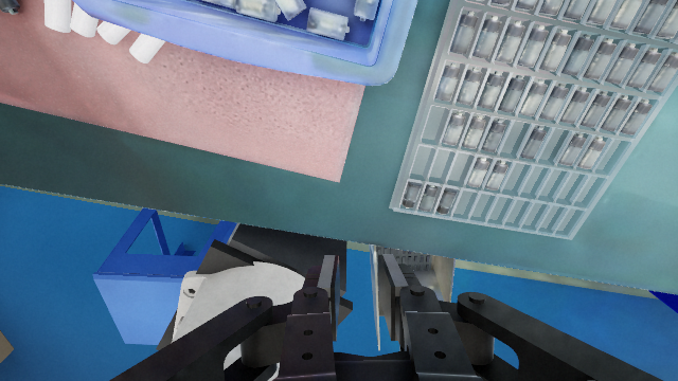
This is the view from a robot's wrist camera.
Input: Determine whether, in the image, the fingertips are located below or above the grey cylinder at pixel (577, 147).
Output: Below.
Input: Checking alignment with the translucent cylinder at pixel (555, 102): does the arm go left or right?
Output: Right.
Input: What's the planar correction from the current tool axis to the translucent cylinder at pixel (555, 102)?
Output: 15.0 cm to the right; 9.2 cm up.
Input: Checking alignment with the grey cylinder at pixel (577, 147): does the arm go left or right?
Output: Right.
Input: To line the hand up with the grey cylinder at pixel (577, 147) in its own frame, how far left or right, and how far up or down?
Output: 17.9 cm to the right; 5.9 cm up.
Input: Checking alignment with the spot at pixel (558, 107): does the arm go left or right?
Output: Right.
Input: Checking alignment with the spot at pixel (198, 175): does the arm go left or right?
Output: Left.
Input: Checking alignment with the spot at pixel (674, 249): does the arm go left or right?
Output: Right.
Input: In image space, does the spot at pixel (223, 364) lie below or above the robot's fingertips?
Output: Below.
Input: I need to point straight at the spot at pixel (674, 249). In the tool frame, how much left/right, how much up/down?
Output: 31.9 cm to the right; 4.3 cm down.
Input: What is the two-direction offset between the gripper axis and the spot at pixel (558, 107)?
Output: 15.3 cm to the right; 8.9 cm up.
